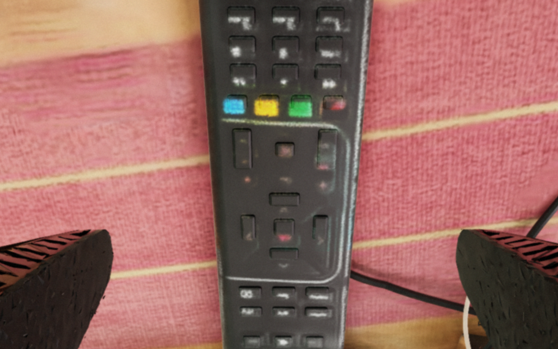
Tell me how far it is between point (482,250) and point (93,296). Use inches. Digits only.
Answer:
3.1
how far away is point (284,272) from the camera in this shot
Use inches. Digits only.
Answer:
7.2
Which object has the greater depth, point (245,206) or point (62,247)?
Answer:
point (245,206)
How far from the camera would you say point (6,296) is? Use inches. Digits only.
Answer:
3.0
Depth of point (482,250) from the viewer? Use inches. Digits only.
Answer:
4.1
